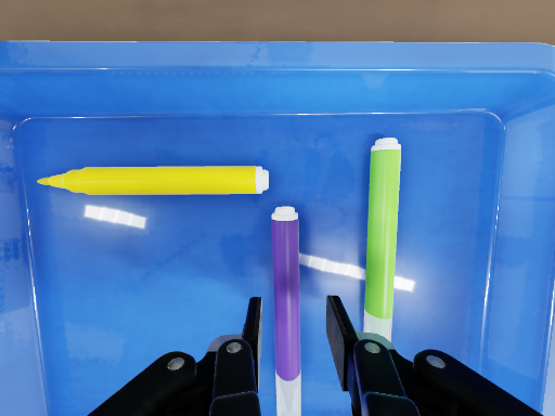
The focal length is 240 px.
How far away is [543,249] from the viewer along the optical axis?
126 mm

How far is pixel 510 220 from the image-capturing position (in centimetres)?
13.8

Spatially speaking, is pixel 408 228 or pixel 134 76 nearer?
pixel 134 76

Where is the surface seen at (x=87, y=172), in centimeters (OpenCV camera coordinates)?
(-10.0, -1.9, 12.5)

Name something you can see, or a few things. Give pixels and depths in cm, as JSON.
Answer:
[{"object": "green pen", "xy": [387, 203], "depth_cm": 12.7}, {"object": "purple pen", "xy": [284, 219], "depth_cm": 12.7}, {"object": "yellow pen", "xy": [247, 184], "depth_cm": 12.5}]

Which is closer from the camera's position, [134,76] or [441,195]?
[134,76]

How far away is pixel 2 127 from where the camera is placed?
0.431 ft

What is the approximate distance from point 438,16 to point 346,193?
0.111m

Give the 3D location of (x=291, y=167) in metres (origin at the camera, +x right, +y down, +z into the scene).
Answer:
(0.008, -0.024, 0.139)

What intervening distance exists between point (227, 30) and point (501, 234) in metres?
0.199

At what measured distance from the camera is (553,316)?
12.6 cm

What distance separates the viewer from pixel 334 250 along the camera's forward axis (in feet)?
0.476

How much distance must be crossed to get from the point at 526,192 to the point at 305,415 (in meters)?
0.190

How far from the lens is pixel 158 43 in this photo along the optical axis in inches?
4.20

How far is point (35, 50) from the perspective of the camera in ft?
0.346

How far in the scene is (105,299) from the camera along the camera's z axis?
147 millimetres

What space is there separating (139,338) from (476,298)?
0.703 feet

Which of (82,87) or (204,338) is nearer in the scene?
(82,87)
